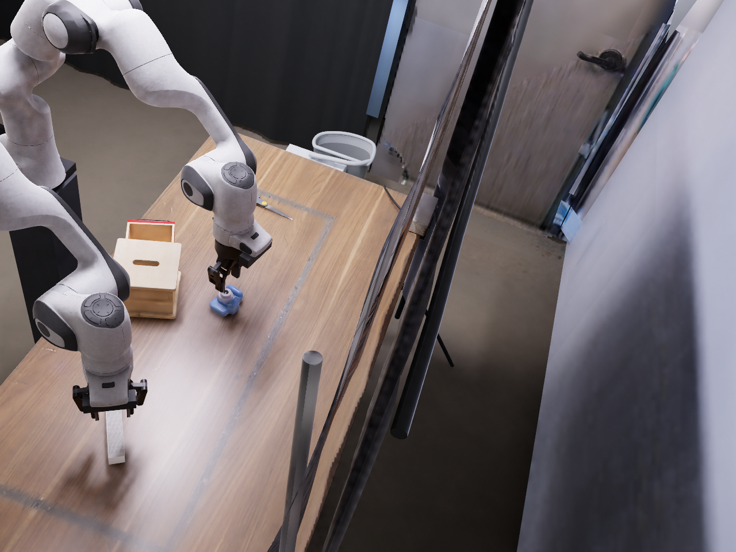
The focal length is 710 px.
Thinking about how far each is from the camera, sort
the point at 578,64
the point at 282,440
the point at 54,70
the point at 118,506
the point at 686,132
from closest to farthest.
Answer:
the point at 118,506, the point at 282,440, the point at 54,70, the point at 686,132, the point at 578,64

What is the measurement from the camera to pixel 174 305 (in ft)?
5.63

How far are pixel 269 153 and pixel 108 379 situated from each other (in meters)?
1.11

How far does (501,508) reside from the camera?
2.51 m

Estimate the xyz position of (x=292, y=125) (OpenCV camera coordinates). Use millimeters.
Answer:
(-377, -750, 3521)

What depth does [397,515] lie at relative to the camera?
2.41m

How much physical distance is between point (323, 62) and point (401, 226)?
92.65 inches

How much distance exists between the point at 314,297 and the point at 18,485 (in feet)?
2.61

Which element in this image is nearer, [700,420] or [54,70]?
[700,420]

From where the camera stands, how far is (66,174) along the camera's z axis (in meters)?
1.93

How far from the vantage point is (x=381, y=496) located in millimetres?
2442

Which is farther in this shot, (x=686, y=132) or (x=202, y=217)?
(x=686, y=132)

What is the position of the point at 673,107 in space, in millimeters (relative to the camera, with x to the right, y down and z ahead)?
(1164, -644, 2692)

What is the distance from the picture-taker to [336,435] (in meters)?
1.58

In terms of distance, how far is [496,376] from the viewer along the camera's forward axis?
2901 millimetres

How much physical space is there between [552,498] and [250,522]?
3.997 ft

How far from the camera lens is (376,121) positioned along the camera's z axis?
133.64 inches

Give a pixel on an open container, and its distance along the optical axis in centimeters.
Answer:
[345,145], 330.7 centimeters
